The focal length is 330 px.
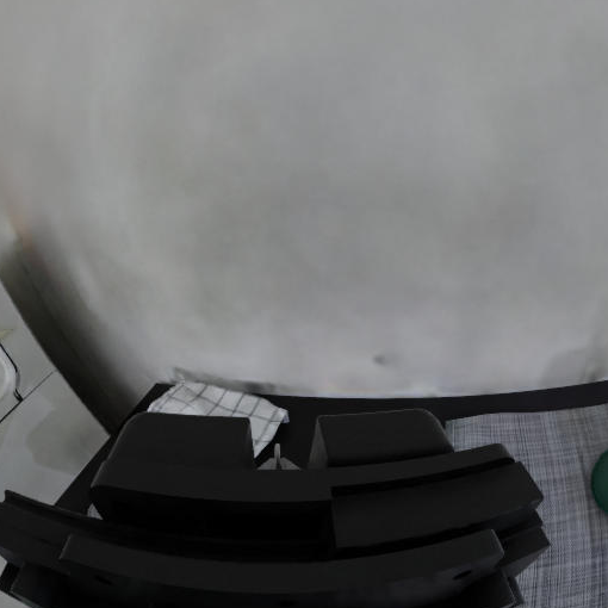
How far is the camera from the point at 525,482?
3.4cm

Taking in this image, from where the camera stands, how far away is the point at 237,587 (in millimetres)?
23

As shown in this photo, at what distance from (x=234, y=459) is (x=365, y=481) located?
0.67 inches

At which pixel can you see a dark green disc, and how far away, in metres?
(605, 460), 0.229 metres

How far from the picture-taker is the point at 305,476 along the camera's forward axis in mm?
37

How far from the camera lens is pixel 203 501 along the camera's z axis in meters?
0.032

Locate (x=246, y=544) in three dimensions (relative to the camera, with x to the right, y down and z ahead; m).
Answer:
(-0.006, 0.030, 0.033)

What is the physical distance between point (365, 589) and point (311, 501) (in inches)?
0.48

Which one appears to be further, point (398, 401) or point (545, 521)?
point (398, 401)

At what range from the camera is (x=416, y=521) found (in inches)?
1.24

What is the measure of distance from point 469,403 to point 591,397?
17.6 cm

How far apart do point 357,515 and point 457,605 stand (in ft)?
0.076

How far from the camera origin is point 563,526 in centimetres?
20.3

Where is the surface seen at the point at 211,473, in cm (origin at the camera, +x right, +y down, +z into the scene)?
(-1.1, 2.1, 3.6)

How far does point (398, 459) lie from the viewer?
0.136 ft

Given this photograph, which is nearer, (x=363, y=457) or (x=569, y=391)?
(x=363, y=457)

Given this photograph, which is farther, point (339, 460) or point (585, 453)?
point (585, 453)

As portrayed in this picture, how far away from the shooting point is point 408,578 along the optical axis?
0.078 feet
